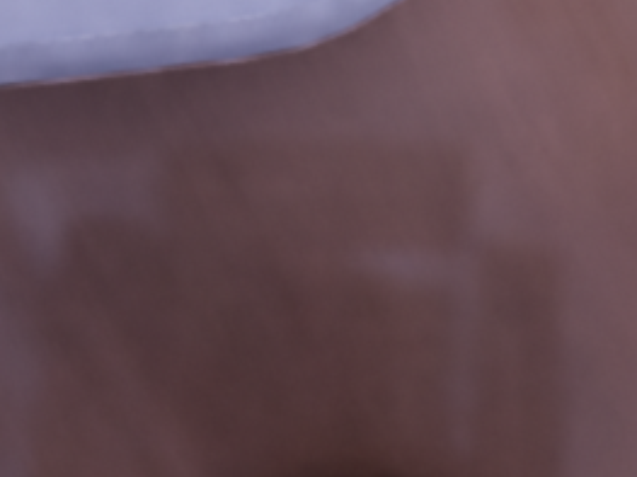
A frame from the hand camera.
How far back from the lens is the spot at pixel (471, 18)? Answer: approximately 17.2cm
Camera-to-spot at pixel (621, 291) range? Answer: approximately 17.4cm
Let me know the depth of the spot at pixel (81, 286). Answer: approximately 17.4cm
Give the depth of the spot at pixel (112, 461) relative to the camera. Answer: approximately 17.6cm
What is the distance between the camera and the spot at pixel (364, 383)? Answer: approximately 17.5cm
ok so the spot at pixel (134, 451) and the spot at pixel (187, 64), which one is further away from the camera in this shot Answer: the spot at pixel (134, 451)
